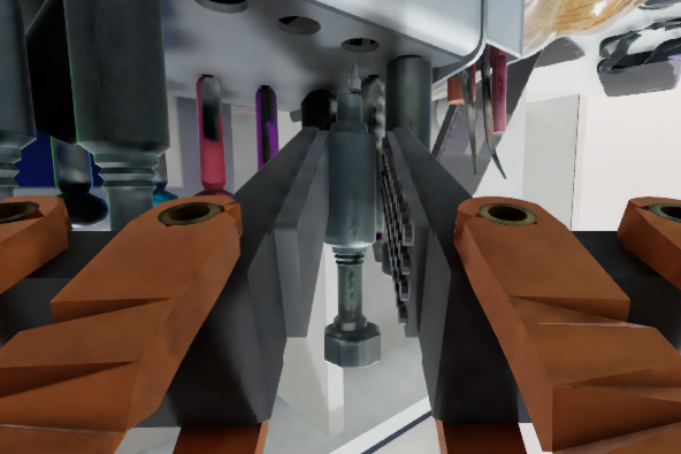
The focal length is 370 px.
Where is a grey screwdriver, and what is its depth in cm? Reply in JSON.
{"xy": [352, 161], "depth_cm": 10.0}
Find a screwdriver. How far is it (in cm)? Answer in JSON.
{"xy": [264, 132], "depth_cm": 15.1}
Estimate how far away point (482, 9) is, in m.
0.116
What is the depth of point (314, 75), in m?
0.137
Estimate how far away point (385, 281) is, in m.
0.449
